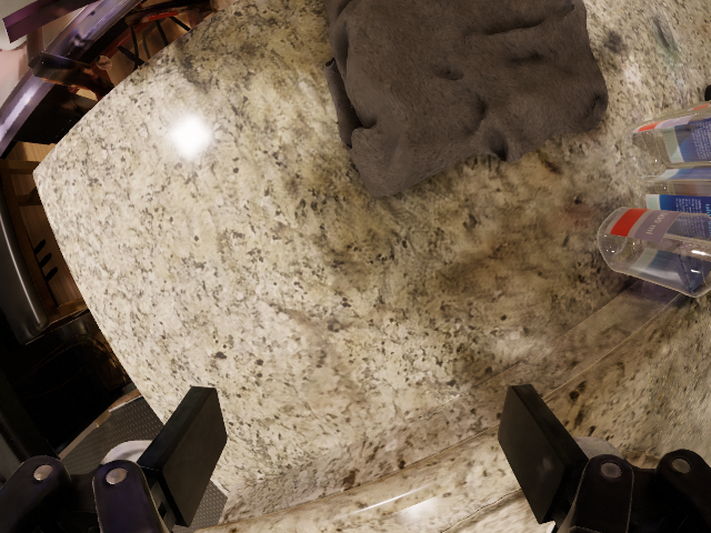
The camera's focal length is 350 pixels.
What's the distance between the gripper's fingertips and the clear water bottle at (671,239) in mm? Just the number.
274

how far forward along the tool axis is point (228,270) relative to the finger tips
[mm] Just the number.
212

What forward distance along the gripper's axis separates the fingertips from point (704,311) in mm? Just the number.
96

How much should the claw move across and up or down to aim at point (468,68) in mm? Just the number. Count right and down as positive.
[89, -167]

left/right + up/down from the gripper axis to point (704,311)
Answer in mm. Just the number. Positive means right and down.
[318, 21]

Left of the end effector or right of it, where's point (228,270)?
left

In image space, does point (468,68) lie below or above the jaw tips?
above

